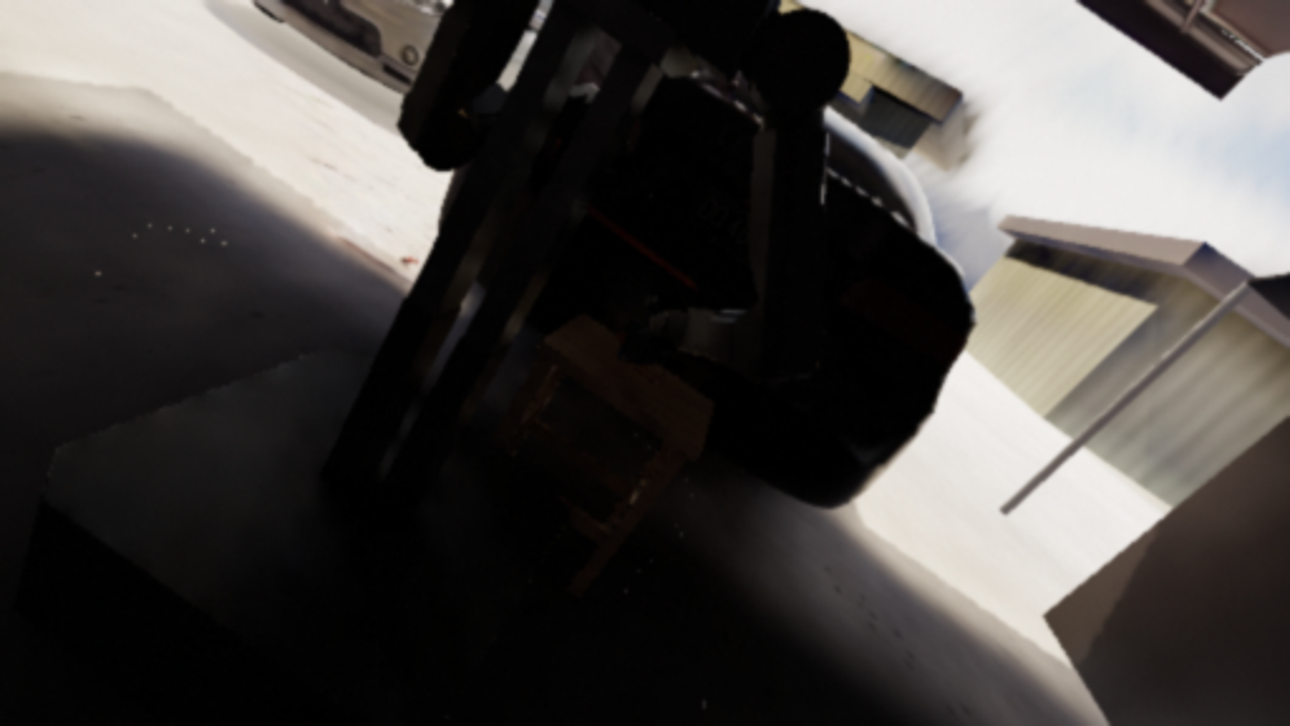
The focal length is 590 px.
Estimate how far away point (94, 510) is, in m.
0.717
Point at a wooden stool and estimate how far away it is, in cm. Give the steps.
Location: (648, 407)
Endpoints: (518, 393), (652, 506)
Size in pixels = √((652 - 518)² + (506 - 393)²) = 175 px
Actual size ≈ 37.8 cm
Depth = focal length × actual size / size in pixels = 590 × 37.8 / 175 = 127.4 cm
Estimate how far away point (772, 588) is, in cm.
188.2
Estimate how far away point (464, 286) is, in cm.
85.3
